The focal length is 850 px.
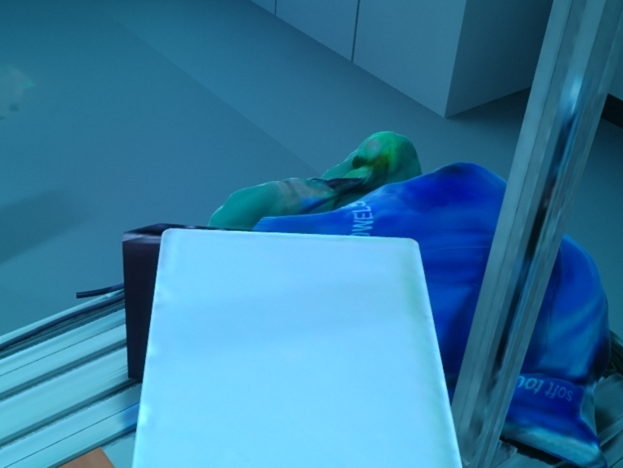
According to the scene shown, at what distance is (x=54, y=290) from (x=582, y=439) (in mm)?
1468

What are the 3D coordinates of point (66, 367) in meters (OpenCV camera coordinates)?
(-0.208, 0.114, 0.724)

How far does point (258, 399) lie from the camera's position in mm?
447

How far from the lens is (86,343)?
29.20 inches

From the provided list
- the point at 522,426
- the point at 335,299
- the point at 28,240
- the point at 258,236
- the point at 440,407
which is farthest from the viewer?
the point at 28,240

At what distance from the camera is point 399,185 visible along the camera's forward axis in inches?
30.21

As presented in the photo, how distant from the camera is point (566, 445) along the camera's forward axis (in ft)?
2.09

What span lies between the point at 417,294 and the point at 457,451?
119 mm

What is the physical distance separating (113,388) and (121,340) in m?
0.06

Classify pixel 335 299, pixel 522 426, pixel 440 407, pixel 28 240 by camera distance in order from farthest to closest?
pixel 28 240, pixel 522 426, pixel 335 299, pixel 440 407

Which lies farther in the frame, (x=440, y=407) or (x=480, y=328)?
(x=480, y=328)

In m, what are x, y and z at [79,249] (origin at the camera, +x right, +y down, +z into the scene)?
(-0.551, 0.036, 2.014)

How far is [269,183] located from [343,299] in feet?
1.01

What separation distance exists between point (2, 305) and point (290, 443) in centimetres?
156.2

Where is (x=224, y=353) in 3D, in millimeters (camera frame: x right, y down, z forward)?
(-48, 66, 471)

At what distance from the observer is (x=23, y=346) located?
0.75 meters

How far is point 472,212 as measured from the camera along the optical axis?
701 mm

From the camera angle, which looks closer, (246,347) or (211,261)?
(246,347)

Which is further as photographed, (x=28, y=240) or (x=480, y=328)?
(x=28, y=240)

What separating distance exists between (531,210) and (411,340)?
10.3cm

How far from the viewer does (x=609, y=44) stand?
44.3cm

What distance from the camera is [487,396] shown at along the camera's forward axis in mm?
583

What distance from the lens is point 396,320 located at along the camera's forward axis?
503 mm
